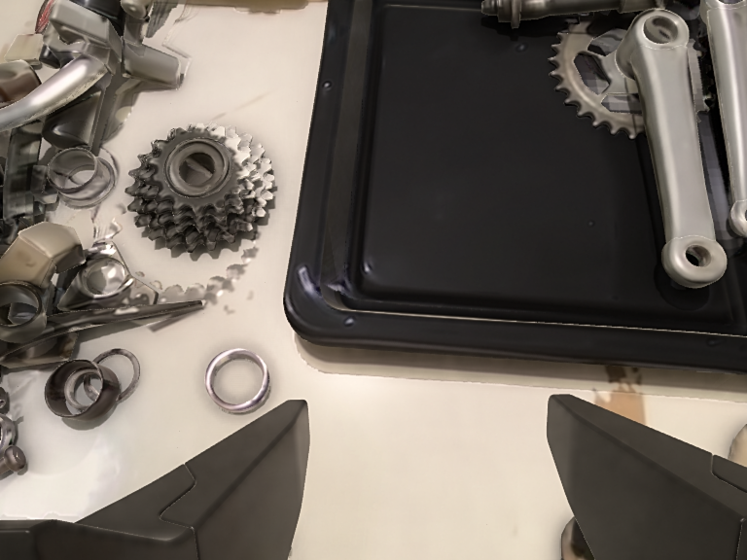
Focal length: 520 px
the silver crankset @ (638, 65) horizontal offset from tool tip: 15.8 centimetres right.
fingertip-to-metal ring @ (224, 358) distance: 21.7 centimetres.
the bracket @ (17, 285) camera distance: 26.7 centimetres.
side offset from the fingertips to the metal bearing cup @ (90, 412): 16.9 centimetres left.
finger alignment to the grey freewheel cassette @ (225, 170): 10.5 centimetres left; 4.5 centimetres up.
gripper lateral delta to the bracket @ (17, 285): 19.7 centimetres left.
